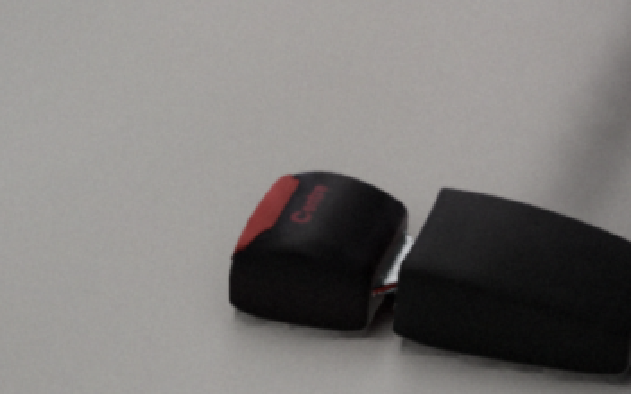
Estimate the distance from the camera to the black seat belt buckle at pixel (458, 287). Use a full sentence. Looking through the camera, the black seat belt buckle at pixel (458, 287) is about 94.2 centimetres away.
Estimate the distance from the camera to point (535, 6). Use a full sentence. Seen from the camera, point (535, 6) lies at a depth of 114.3 centimetres.
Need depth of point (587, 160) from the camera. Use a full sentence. The camera sees point (587, 160) at a depth of 105.4 centimetres.
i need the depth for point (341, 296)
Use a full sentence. The picture puts point (341, 296) at a depth of 95.8 centimetres.
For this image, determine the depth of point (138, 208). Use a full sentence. Looking through the camera, point (138, 208) is about 102.7 centimetres away.
